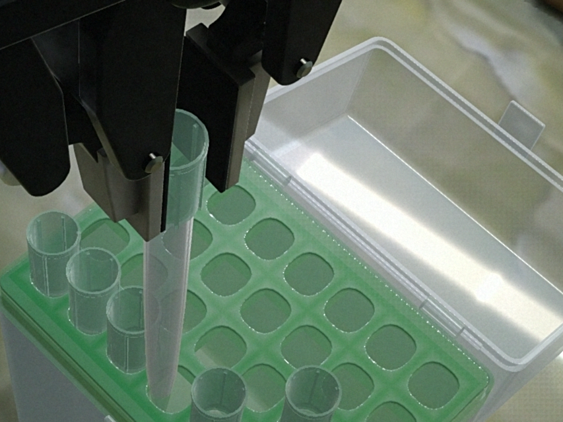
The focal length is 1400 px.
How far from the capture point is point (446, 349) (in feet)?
1.331

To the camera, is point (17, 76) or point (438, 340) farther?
point (438, 340)

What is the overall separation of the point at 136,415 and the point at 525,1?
35.4 centimetres

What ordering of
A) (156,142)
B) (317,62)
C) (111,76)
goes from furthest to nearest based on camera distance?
1. (317,62)
2. (156,142)
3. (111,76)

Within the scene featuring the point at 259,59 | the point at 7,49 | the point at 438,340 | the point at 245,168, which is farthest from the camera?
the point at 245,168

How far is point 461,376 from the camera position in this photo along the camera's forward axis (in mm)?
401

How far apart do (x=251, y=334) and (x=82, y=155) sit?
147 mm

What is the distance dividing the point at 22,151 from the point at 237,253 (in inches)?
7.86

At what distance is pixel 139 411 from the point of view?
1.264ft

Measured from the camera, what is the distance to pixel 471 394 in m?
0.399

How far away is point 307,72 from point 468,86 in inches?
14.84

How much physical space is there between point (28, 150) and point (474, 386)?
0.695 feet

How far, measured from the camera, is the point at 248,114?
0.911 feet

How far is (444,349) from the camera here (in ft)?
1.331

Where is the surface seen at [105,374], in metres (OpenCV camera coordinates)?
(-0.049, 0.046, 0.390)

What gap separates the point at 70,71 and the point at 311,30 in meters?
0.049

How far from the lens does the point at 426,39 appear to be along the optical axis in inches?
25.30

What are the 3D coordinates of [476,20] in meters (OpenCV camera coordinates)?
(0.091, -0.089, 0.652)

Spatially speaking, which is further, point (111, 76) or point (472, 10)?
point (472, 10)

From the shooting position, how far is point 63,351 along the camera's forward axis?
1.292 feet

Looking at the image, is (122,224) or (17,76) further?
(122,224)

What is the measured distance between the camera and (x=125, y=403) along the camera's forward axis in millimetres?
386

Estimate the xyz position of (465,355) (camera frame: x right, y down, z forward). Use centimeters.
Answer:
(5.3, 4.2, 40.5)
